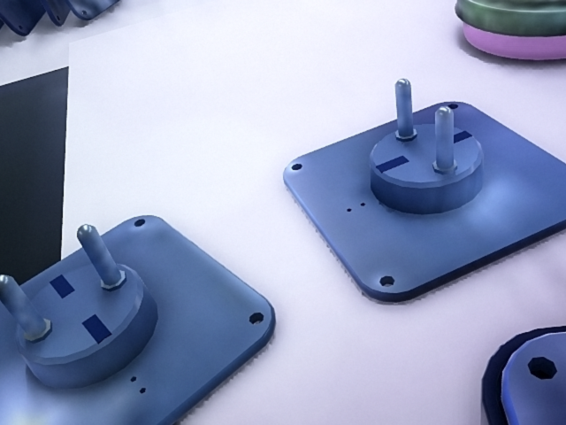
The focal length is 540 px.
I'm trying to figure out if the surface at (65, 189) or the surface at (259, 279) is closer to the camera. Which? Return JSON.
=> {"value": "surface at (259, 279)"}
Which is further off, the blue square plate seen at (465, 191) or the surface at (347, 97)? Return JSON.
=> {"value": "surface at (347, 97)"}
Please tell me the depth of the surface at (39, 113) as seen from the camera. Give it in centimeters. Return JSON.
=> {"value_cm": 23.9}
I'm wondering how far the blue square plate seen at (465, 191) is from the surface at (446, 289). Give it in centimeters. Return JSON.
=> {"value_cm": 2.8}
